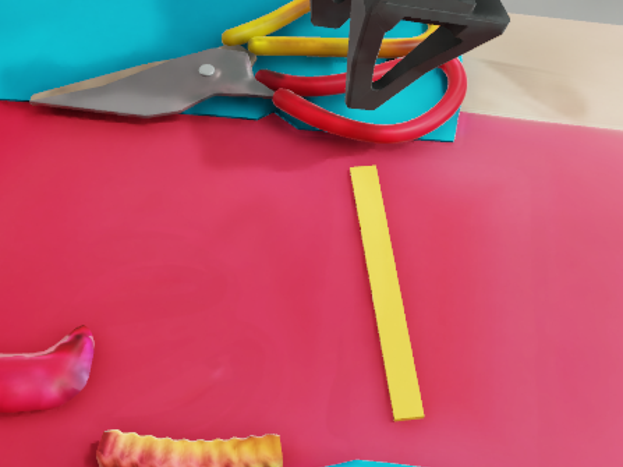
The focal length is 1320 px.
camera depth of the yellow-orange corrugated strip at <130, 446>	531 mm
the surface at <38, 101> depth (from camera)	651 mm
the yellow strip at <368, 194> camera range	626 mm
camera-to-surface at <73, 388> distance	555 mm
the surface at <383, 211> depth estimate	620 mm
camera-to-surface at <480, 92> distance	674 mm
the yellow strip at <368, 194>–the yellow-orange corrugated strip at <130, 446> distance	170 mm
